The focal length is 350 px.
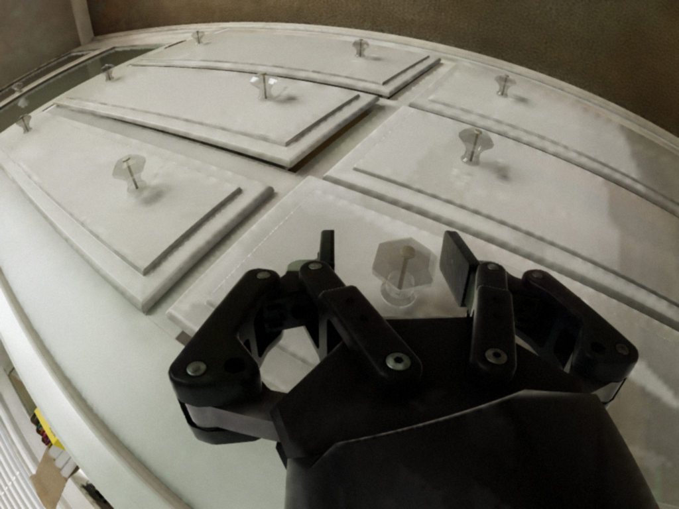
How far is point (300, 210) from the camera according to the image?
231 mm

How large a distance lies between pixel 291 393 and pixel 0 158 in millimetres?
657

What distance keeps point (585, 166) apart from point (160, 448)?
0.49 metres

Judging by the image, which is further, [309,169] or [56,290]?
[309,169]

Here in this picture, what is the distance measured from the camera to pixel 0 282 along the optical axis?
7.39 inches

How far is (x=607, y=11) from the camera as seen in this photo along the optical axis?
41.4cm

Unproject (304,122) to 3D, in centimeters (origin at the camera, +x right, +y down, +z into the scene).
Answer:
(-3.6, -13.8, 34.5)

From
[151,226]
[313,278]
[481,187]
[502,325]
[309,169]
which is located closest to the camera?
[502,325]

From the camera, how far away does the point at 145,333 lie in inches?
7.67

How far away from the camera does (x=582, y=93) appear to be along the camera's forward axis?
1.779 ft

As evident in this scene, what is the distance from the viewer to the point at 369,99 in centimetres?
40.1

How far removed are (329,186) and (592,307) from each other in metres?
0.20

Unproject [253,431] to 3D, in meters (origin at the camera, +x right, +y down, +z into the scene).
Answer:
(-0.022, 0.045, 0.079)

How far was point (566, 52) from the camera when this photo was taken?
521mm

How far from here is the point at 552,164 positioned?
0.32 m

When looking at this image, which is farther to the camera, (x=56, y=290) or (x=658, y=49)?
(x=658, y=49)

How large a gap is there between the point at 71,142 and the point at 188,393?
0.48m
